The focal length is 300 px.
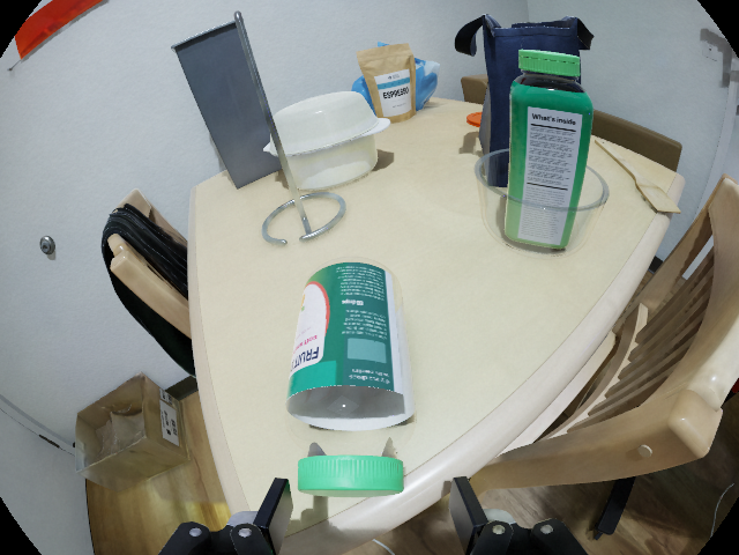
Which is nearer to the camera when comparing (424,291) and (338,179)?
(424,291)

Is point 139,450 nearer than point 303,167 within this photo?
No

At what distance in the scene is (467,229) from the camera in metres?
0.338

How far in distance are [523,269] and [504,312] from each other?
0.204ft

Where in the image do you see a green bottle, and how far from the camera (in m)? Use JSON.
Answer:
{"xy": [536, 163], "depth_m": 0.222}

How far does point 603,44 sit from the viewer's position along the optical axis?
714mm

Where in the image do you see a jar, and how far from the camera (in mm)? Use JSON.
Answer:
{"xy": [333, 383], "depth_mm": 142}

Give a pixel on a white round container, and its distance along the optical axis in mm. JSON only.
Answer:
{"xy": [301, 119], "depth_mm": 400}

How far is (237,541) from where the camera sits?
66mm

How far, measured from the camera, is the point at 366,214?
40.3cm

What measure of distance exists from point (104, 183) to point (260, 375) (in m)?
0.823

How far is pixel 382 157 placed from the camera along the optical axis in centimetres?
54.8

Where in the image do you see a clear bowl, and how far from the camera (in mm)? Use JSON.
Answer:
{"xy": [542, 226], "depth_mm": 233}

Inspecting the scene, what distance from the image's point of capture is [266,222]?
43.2cm

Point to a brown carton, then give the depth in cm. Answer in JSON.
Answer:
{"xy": [137, 435], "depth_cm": 80.8}

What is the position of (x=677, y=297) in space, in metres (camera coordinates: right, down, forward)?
(0.458, 0.030, 0.268)

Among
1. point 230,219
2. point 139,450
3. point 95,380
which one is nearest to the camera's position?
point 230,219

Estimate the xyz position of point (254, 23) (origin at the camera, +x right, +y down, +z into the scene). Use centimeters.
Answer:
(-32.1, -70.7, 56.7)

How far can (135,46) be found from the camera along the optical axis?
429 mm

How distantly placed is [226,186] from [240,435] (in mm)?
606

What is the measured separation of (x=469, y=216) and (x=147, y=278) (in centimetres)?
44.0

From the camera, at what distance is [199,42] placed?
1.204 ft
